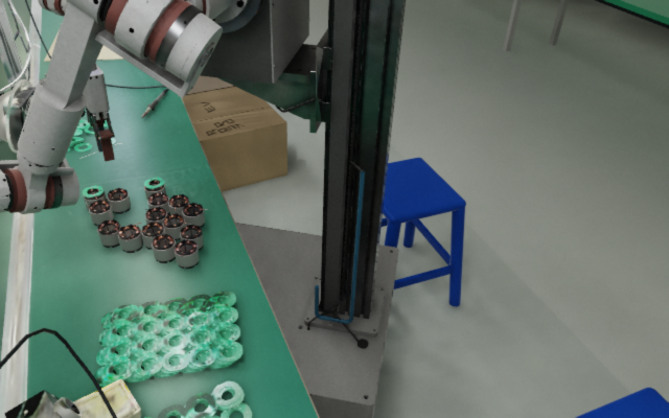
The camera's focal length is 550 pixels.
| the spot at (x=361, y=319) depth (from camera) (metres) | 1.403 |
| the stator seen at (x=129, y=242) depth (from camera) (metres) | 1.076 |
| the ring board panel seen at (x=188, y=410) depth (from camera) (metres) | 0.803 |
